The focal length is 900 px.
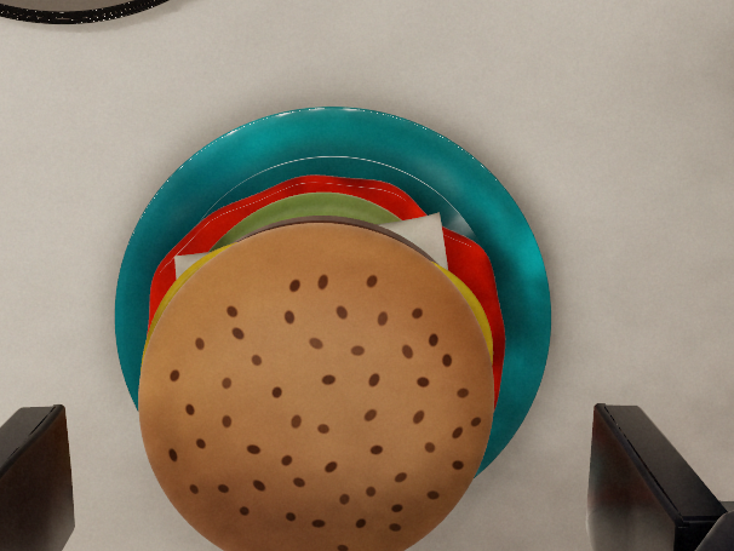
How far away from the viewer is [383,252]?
0.511 ft

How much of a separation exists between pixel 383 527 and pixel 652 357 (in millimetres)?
95

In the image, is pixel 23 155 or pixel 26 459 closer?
pixel 26 459

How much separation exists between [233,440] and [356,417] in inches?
0.84

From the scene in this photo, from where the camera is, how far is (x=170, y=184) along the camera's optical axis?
199 millimetres

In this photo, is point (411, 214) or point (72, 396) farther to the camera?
point (72, 396)

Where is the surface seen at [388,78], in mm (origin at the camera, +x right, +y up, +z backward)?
(5, 45, -205)

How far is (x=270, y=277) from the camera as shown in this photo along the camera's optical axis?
0.152m

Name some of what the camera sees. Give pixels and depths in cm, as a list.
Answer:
- toy hamburger (388,383): 15.0 cm

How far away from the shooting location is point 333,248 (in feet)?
0.505

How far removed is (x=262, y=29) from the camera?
7.95 inches

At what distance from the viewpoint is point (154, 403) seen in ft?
0.515

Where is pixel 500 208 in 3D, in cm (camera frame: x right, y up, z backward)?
(3.0, 1.5, -20.2)

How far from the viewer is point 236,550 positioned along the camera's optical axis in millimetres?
162

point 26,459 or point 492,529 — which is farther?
point 492,529

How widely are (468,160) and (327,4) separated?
4.7 cm

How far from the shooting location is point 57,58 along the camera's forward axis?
7.97 inches

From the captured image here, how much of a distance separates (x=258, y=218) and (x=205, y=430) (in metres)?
0.050
